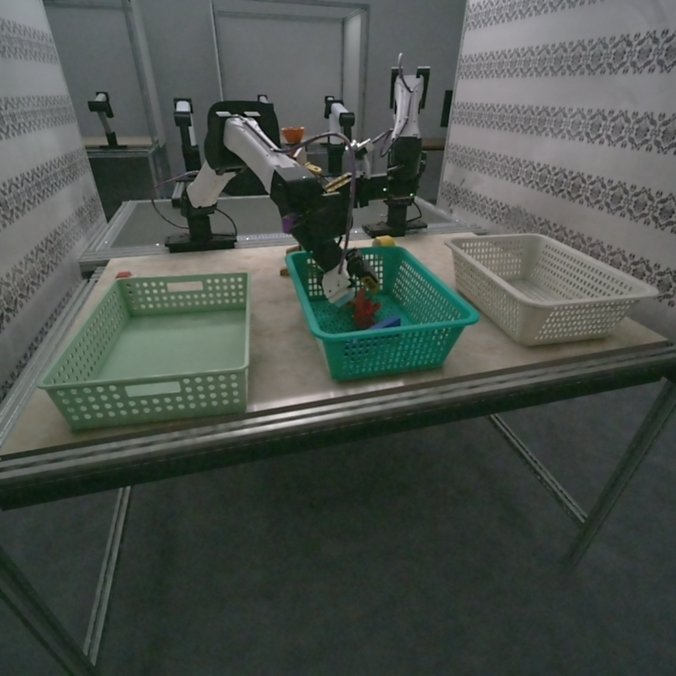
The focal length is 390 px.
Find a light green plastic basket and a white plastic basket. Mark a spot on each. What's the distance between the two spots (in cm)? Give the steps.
Light green plastic basket: pixel (162, 368), depth ≈ 64.1 cm
White plastic basket: pixel (506, 293), depth ≈ 71.4 cm
Difference across the image ≈ 60.6 cm
Depth difference = 71.4 − 64.1 = 7.3 cm
Distance = √(difference across the image² + depth difference²) = √(60.6² + 7.3²) = 61.0 cm
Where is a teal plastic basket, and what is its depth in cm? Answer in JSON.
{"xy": [390, 275], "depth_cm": 87.5}
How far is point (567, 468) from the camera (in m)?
1.459
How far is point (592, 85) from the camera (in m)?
0.903
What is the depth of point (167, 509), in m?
1.290
